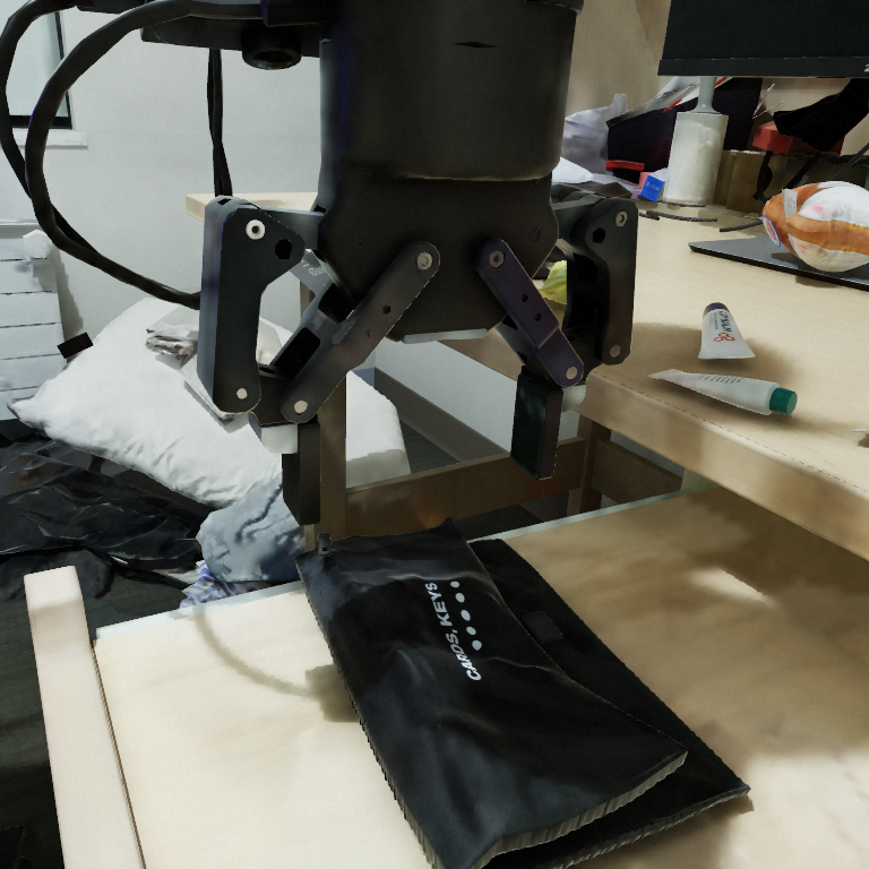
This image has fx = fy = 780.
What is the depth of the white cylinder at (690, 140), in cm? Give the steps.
Actual size ≈ 6.3 cm
Edges: (673, 137), (722, 146)
Apparent size = √((722 - 673)² + (146 - 137)²) = 50 px
Depth = focal length · actual size / apparent size = 780 · 6.3 / 50 = 98.3 cm
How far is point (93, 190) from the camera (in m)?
1.876
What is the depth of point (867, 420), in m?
0.363
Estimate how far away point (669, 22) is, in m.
0.854
